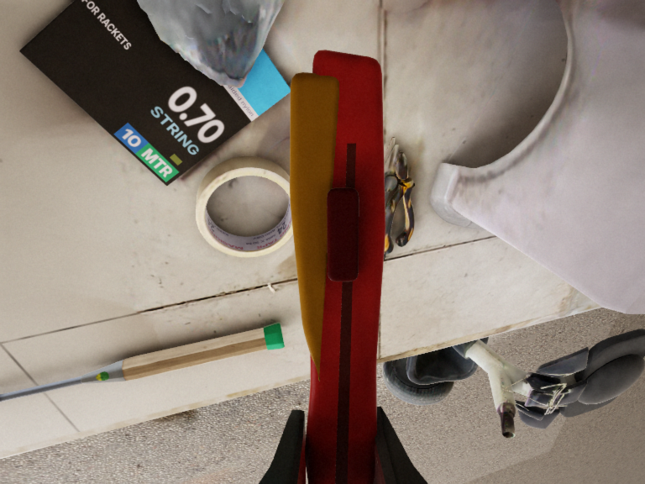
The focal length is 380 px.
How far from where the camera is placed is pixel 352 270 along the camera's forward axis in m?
0.11

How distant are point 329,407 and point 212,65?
0.790 ft

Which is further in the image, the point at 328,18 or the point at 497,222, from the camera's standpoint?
the point at 497,222

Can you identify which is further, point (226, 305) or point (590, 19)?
point (226, 305)

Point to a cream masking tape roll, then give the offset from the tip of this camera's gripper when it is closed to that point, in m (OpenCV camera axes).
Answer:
[266,240], offset (-0.060, -0.074, 0.228)

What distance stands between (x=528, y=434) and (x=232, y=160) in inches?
75.62

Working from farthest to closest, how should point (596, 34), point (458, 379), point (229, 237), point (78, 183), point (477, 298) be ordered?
point (458, 379) → point (477, 298) → point (229, 237) → point (78, 183) → point (596, 34)

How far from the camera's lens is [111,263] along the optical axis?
36.2 cm

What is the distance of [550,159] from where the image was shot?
10.96 inches

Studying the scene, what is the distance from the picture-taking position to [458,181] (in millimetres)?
363

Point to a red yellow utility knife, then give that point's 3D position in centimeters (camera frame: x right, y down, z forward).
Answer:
(352, 138), at (0.8, -2.8, 10.5)

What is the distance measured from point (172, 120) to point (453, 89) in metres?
0.24

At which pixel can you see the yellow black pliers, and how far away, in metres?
[408,187], 0.375 metres

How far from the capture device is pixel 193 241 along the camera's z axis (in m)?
0.37

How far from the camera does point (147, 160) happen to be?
31.2 cm

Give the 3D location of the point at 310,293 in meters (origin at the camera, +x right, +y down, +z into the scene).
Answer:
(-0.004, 0.015, 0.113)

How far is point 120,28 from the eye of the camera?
258mm

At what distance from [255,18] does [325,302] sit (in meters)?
0.23

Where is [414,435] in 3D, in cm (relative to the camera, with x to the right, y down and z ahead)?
(33.8, 71.2, 141.0)

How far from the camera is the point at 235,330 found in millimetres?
449
